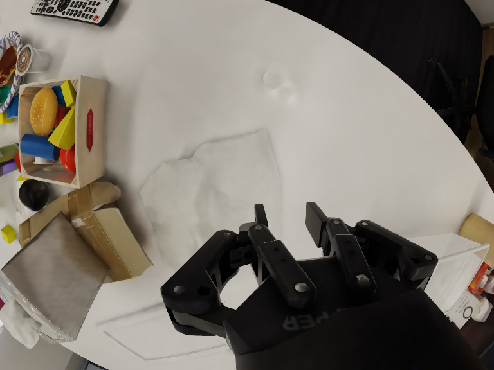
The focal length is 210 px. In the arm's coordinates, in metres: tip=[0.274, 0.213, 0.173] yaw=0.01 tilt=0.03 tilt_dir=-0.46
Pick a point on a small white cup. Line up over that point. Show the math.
Small white cup: at (42, 63)
Where the gripper would land: (265, 176)
Error right in the image ≈ -0.329 m
Error up in the image ≈ 0.203 m
Image right, in the arm's axes = (cos(yaw), sin(yaw)) = (cos(0.01), sin(0.01)) = (1.000, 0.010)
Image up, in the arm's axes = (-sin(yaw), cos(yaw)) = (-0.010, 1.000)
Move = error right · image right + error up · image up = -0.329 · (1.000, 0.010) + 0.203 · (-0.010, 1.000) = (-0.331, 0.200) m
Goal = tip + move = (0.274, 0.213) + (-0.331, 0.200) = (-0.057, 0.413) m
Length of the move = √((-0.331)² + 0.200²) = 0.387 m
Lined up before the move (within 0.02 m)? 0.387 ≥ 0.02, so no
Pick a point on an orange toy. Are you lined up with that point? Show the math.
Orange toy: at (38, 112)
Where the gripper would land: (265, 176)
Error right in the image ≈ -0.291 m
Error up in the image ≈ 0.119 m
Image right, in the arm's axes = (cos(yaw), sin(yaw)) = (cos(0.01), sin(0.01)) = (1.000, 0.010)
Image up, in the arm's axes = (-sin(yaw), cos(yaw)) = (-0.010, 1.000)
Move = error right · image right + error up · image up = -0.291 · (1.000, 0.010) + 0.119 · (-0.010, 1.000) = (-0.292, 0.116) m
Goal = tip + move = (0.274, 0.213) + (-0.292, 0.116) = (-0.018, 0.329) m
Length of the move = √((-0.292)² + 0.116²) = 0.314 m
Lined up (within 0.02 m)? 0.314 ≥ 0.02, so no
